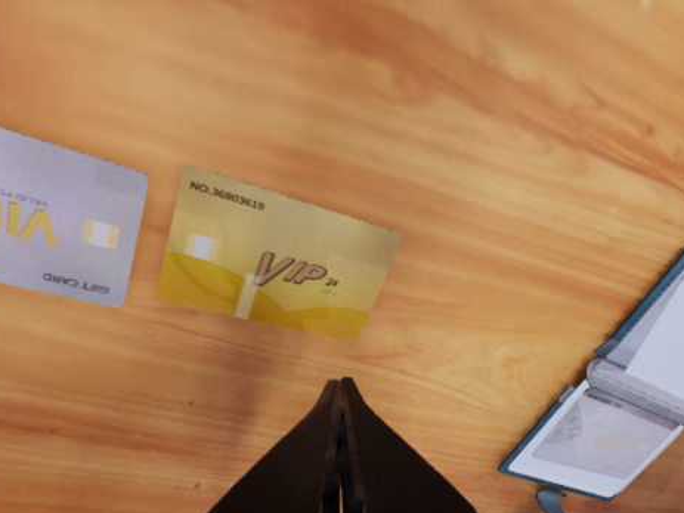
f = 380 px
Where do I need to move, side to side and up and down, to be pointing at the yellow card at (x=336, y=284) (mm)? Answer in JSON. Count right and up as positive.
Answer: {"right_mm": -2, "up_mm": 47}
Which way is the surface at (x=461, y=317) from the fingertips, left or right, and how far (mm)? Answer in JSON. Use signs: + is right.
Answer: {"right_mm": 57}
In the approach direction, what's the distance between the fingertips and the yellow card at (x=336, y=284) (mm)? Answer in JSON.
Answer: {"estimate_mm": 18}
how far forward along the gripper's axis is the surface at (x=461, y=317) relative to the finger tips
(Unit: mm) Answer in JSON.
Answer: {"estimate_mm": 37}
